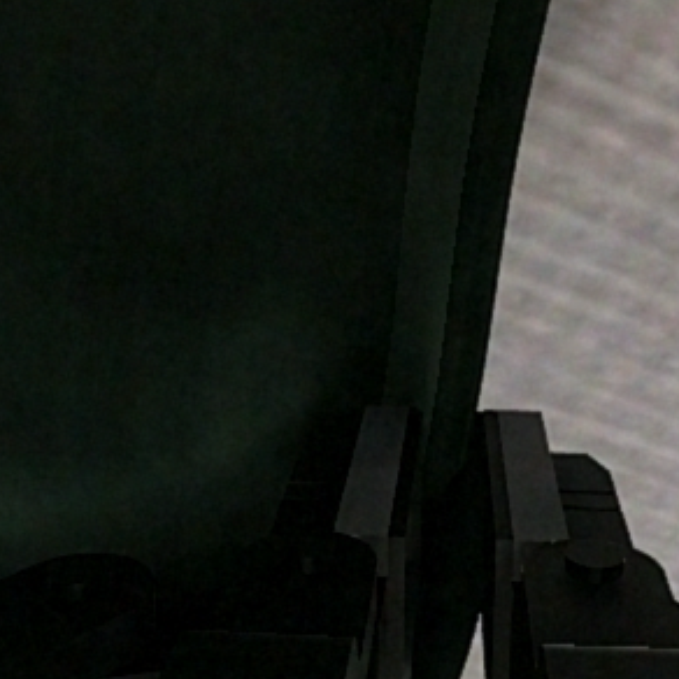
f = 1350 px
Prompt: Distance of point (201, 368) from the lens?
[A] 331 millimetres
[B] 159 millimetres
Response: [B] 159 millimetres

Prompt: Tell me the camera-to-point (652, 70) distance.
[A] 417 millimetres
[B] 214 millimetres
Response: [B] 214 millimetres

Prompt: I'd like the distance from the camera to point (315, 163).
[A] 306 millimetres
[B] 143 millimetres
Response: [B] 143 millimetres

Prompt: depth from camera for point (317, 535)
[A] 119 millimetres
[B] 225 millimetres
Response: [A] 119 millimetres

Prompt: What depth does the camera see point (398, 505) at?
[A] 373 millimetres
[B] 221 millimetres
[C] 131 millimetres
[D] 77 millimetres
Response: [C] 131 millimetres

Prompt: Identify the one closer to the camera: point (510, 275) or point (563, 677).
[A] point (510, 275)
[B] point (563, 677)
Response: [B] point (563, 677)

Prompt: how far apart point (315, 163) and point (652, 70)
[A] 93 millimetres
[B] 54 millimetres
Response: [A] 93 millimetres

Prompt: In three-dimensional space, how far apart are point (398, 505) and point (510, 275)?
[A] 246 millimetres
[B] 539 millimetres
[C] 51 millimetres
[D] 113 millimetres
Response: [D] 113 millimetres

